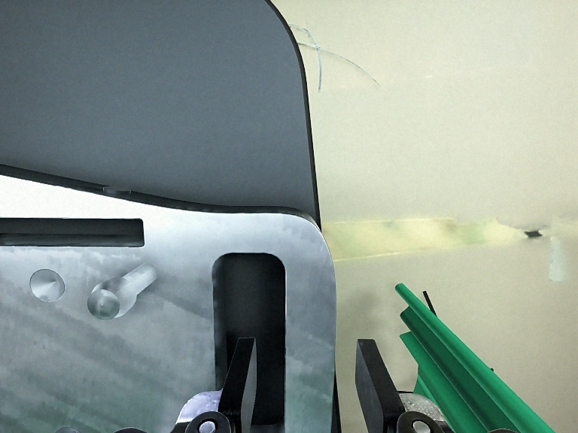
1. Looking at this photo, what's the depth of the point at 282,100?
11.6 cm.
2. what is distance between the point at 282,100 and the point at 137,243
roughly 8.2 cm
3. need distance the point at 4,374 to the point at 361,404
14.4 cm or so.
